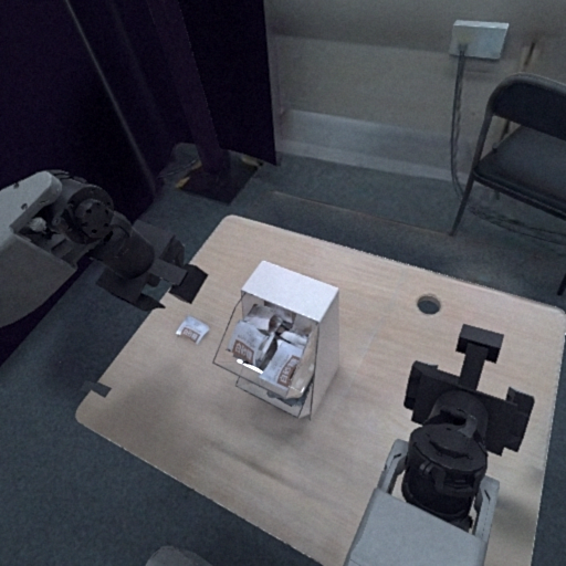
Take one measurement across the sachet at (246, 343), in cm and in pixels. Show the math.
Real size ≈ 5.1 cm
Opposite edges: (240, 357), (254, 326)
Size in pixels = √((254 - 240)² + (357 - 326)²) = 34 px
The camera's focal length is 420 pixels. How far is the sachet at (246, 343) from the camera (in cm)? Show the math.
Distance from the camera = focal length × real size / size in pixels = 420 × 5.1 / 34 = 63.0 cm
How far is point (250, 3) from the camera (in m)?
1.616
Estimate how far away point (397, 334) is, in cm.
84.5
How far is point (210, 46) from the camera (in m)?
1.856
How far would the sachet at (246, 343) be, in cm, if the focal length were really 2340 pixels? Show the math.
Distance from the camera = focal length × real size / size in pixels = 2340 × 5.1 / 34 = 351.0 cm
